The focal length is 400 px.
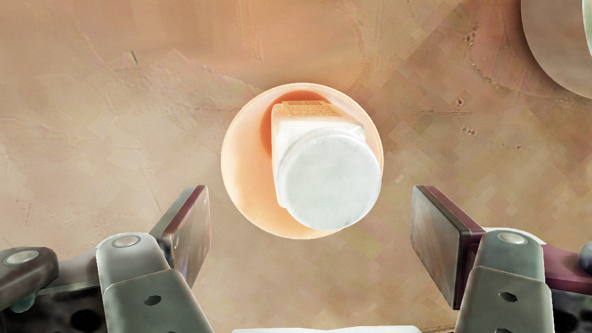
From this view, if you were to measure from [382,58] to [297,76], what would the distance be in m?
0.055

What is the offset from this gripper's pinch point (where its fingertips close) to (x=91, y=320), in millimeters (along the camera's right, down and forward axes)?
(-46, 17, -57)

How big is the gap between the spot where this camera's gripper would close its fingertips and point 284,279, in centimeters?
17.9

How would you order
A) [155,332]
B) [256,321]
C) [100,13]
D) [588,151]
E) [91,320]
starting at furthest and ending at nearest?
[256,321]
[588,151]
[100,13]
[91,320]
[155,332]

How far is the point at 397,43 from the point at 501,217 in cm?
14.5

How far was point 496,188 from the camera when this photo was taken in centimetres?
27.7

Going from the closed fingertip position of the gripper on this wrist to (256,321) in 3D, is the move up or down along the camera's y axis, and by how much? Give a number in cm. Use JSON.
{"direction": "down", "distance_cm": 10.8}

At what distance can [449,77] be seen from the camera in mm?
256

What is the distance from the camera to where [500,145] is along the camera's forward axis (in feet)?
0.882

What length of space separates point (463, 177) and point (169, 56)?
21.3cm

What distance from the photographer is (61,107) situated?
264 millimetres

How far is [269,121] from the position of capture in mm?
263

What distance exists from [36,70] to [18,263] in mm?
231

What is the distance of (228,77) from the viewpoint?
25.8cm

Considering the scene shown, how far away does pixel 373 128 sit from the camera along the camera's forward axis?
0.589 ft

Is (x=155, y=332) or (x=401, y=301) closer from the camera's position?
(x=155, y=332)

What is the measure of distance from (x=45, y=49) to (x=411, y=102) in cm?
23.9

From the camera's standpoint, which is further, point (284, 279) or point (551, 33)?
point (284, 279)

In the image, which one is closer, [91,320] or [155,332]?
[155,332]

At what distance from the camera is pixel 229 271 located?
0.979ft

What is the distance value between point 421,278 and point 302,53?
187 millimetres

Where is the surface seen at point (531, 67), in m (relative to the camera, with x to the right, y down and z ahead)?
(0.151, -0.063, 0.254)

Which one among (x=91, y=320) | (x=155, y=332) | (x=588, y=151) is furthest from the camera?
(x=588, y=151)

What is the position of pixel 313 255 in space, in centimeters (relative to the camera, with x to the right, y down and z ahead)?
(1.3, 6.6, 29.4)

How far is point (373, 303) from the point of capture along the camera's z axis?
0.305 m

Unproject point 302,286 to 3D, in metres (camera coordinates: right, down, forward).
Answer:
(0.005, 0.091, 0.301)

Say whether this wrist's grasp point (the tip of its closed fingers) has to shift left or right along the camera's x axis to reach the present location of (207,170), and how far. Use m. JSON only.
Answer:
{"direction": "left", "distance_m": 0.067}
